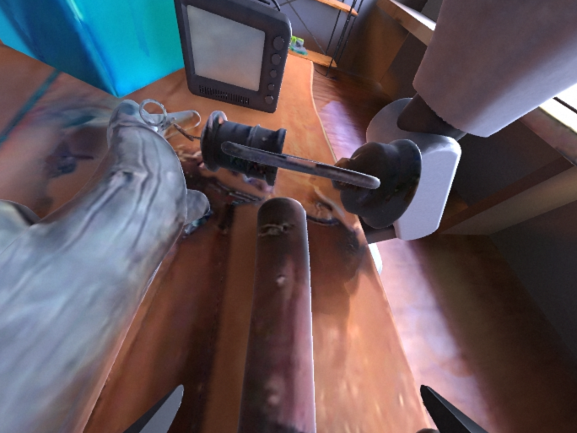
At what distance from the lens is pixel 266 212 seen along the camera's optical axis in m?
0.23

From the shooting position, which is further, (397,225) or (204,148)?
(397,225)

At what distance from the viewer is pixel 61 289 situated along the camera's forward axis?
114 millimetres

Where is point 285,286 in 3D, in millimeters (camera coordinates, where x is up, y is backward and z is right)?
(-69, -187, -2)

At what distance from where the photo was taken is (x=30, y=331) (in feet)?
0.33

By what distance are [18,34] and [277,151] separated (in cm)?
46.4

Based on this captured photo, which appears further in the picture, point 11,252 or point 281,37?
point 281,37

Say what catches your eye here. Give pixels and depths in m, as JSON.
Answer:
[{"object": "small black portable television", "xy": [214, 48], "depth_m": 0.332}]

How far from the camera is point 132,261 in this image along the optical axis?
0.478 feet

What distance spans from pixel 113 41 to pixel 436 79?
0.52 m

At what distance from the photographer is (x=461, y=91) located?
0.27 m

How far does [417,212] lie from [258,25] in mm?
565

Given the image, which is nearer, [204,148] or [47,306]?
[47,306]

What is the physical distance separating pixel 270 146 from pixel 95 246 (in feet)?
0.64

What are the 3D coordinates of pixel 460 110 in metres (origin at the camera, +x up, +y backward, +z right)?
(0.165, -0.286, 0.269)

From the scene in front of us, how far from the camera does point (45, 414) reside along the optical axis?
0.10 metres

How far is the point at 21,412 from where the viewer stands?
3.69 inches

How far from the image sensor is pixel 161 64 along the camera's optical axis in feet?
1.25
